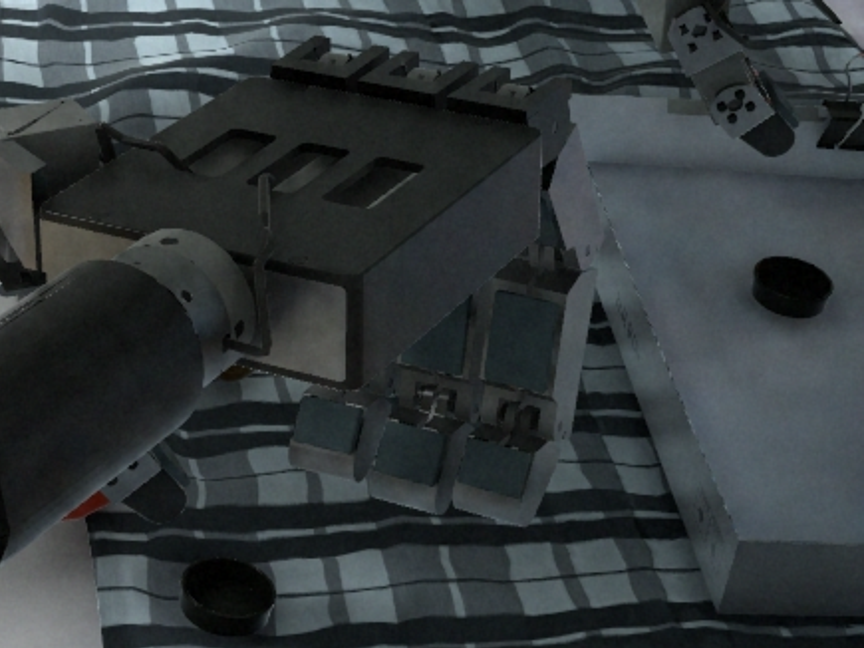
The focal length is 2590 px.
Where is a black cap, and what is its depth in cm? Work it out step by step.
Pixel: (223, 603)
Edges: (180, 590), (273, 603)
Size in the image = √((273 − 180)² + (603 − 590)²) = 94 px
Actual size ≈ 3.4 cm
Depth = focal length × actual size / size in the image = 2590 × 3.4 / 94 = 93.7 cm
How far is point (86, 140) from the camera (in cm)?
74.7
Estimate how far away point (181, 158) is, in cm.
74.9
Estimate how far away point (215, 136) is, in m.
0.764
